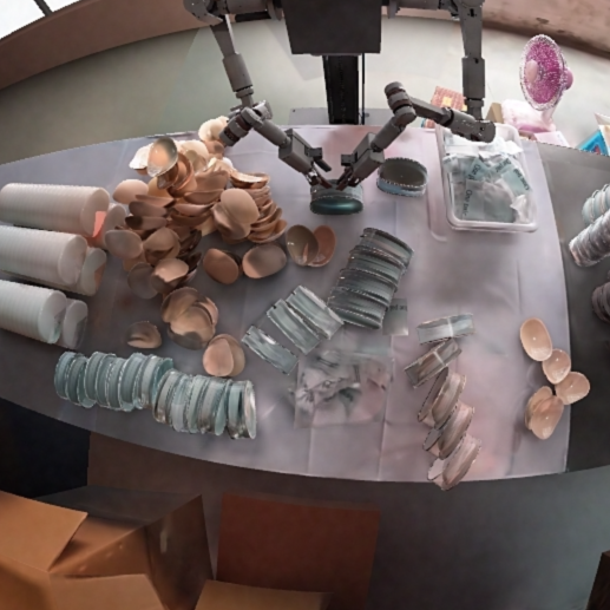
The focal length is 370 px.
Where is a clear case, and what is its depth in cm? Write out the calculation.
Location: (378, 244)
Edge pixels: (362, 235), (409, 262)
Size in pixels = √((409 - 362)² + (262 - 235)²) = 54 px
Physical size ≈ 15.1 cm
Depth = focal length × physical size / size in pixels = 370 × 15.1 / 54 = 103.5 cm
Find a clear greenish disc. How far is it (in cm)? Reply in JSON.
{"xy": [152, 365], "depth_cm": 97.3}
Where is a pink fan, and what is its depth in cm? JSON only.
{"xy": [545, 84], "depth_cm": 108.4}
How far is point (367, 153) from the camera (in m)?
0.81
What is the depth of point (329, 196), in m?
1.03
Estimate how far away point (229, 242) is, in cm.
115.2
